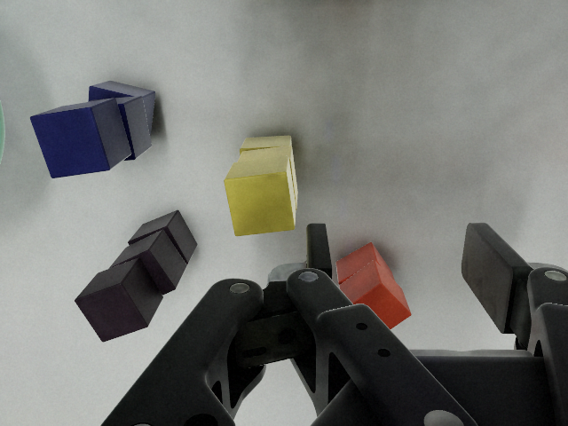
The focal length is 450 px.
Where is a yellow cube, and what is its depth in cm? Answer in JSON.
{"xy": [253, 181], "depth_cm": 18.1}
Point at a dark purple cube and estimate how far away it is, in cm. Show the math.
Location: (162, 272)
Edges: (129, 245), (183, 272)
Apparent span = sqrt((183 - 129)^2 + (272 - 245)^2) = 60 px
Actual span: about 3.3 cm
Distance from the camera = focal length * actual span / apparent span = 450 * 3.3 / 60 = 24.8 cm
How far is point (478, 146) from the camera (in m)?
0.25
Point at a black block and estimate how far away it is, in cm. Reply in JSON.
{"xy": [179, 234], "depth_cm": 25.9}
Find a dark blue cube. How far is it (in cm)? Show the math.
Location: (129, 107)
Edges: (130, 96), (138, 156)
Apparent span = sqrt((138 - 130)^2 + (156 - 96)^2) = 61 px
Actual span: about 2.8 cm
Distance from the camera = focal length * actual span / apparent span = 450 * 2.8 / 61 = 20.7 cm
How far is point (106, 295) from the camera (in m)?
0.20
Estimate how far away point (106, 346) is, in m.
0.31
